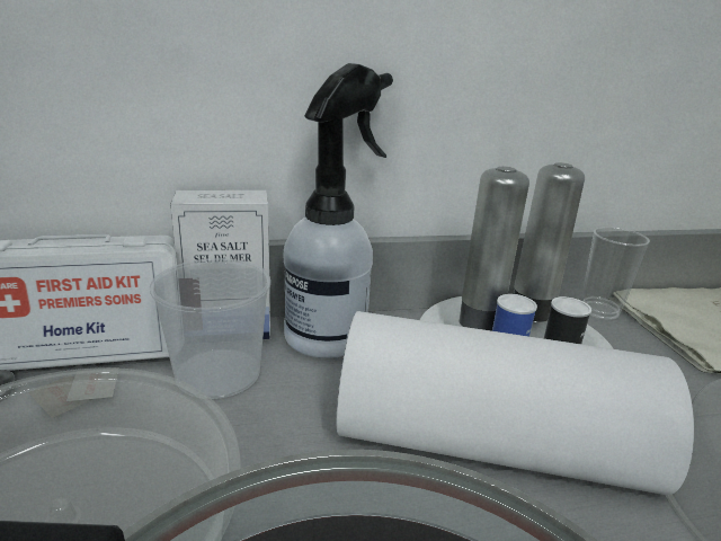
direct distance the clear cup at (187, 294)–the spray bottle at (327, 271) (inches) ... 6.0
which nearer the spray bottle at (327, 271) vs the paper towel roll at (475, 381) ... paper towel roll
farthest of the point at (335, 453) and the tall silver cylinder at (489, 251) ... tall silver cylinder at (489, 251)
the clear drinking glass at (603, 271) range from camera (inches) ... 26.7
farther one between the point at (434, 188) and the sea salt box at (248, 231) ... point at (434, 188)
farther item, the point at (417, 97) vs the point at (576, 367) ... point at (417, 97)
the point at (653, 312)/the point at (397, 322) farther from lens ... point at (653, 312)
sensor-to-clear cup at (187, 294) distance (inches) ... 21.5
